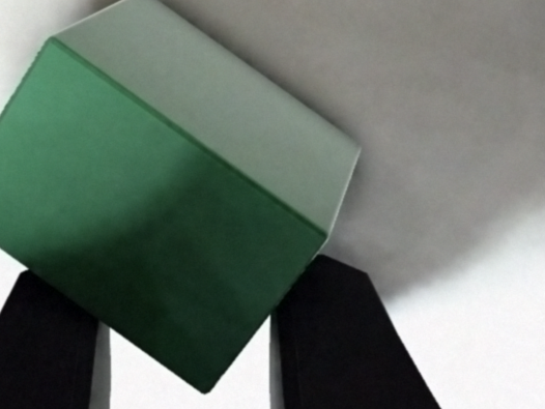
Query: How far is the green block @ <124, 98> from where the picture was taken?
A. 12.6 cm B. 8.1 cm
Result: A. 12.6 cm
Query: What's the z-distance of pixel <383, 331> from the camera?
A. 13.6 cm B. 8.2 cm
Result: A. 13.6 cm
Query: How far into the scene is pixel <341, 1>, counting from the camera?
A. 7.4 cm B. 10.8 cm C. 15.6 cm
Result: C. 15.6 cm
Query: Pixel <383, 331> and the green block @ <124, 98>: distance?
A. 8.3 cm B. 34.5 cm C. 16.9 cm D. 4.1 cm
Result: D. 4.1 cm
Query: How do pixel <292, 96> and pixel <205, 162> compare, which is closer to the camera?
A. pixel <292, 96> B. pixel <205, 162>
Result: B. pixel <205, 162>
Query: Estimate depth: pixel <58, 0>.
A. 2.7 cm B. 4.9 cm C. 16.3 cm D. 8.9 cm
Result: C. 16.3 cm
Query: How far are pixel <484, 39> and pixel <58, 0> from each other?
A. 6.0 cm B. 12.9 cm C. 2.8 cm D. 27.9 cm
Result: A. 6.0 cm
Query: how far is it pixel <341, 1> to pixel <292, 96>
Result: 1.5 cm
